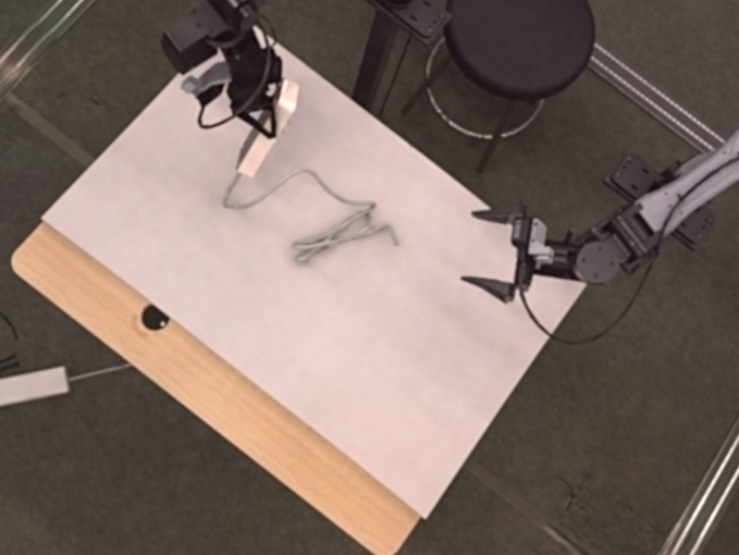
1. Range to the power strip at <246, 167>? Measure in metres.
about 1.32 m
2. Determine the distance from the grey power cord at <319, 248> to the power strip at <246, 167>. Measure in metres.
about 0.19 m
3. How much deeper does the spot at <599, 210> sit in the image than the spot at <179, 545>? Measure in metres.
about 0.32 m
4. Depth to the grey power cord at <319, 248>, please. Measure in metres.
about 1.39 m
5. Taking depth into account, what's the distance between the spot at <16, 333> and the spot at <179, 545>? Measure in metres.
about 0.62 m
6. Estimate how far from the lens the spot at <518, 238> is. Measure in metres.
about 1.14 m
